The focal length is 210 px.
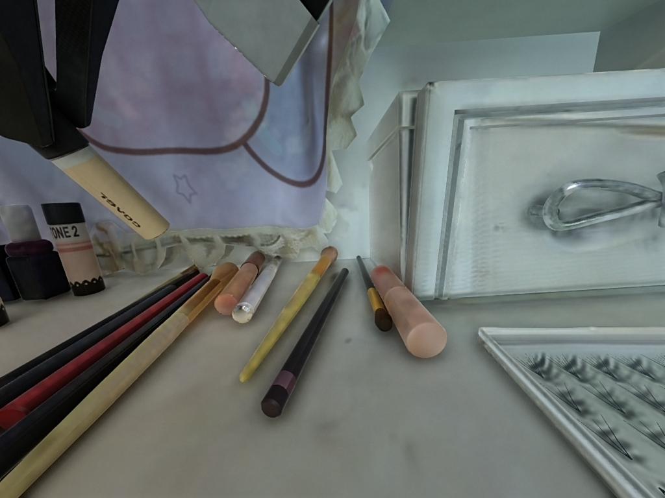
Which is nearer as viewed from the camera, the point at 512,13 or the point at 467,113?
the point at 467,113

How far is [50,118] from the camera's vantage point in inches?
3.36

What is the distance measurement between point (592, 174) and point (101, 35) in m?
0.241

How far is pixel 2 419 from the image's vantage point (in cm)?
6.6

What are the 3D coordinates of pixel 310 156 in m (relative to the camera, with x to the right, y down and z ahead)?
(-0.021, -0.085, 0.197)

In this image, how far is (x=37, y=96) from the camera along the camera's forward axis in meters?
0.077

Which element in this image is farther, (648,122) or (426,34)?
(426,34)

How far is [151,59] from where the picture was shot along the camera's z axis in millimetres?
172

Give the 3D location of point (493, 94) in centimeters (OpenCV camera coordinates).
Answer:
(7.8, -7.5, 10.4)

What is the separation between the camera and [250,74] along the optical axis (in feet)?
0.611

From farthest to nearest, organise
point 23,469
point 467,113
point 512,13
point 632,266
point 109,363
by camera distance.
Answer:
point 512,13, point 632,266, point 467,113, point 109,363, point 23,469

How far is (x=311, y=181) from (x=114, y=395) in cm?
18.5

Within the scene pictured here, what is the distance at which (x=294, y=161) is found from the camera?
0.205m

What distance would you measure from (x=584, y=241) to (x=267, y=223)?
9.40 inches

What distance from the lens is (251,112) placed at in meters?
0.193

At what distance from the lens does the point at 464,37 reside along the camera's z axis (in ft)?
0.628

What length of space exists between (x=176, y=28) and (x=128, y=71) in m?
0.052
